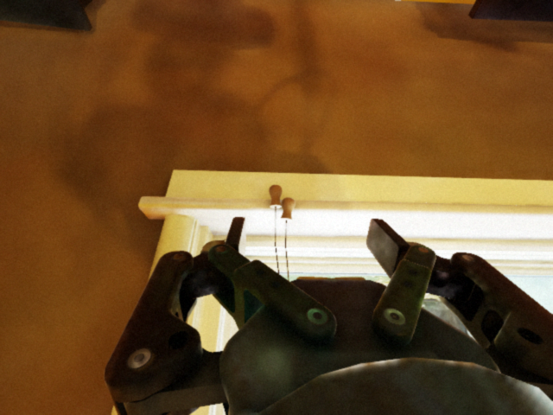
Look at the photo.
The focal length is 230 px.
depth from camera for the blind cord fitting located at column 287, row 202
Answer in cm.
31.4 cm
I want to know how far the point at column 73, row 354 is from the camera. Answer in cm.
26.4 cm
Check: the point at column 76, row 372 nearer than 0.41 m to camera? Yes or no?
yes
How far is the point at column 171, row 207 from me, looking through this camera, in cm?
32.8 cm
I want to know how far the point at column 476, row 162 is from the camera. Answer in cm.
44.1 cm
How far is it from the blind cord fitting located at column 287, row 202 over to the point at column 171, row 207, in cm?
16.2 cm
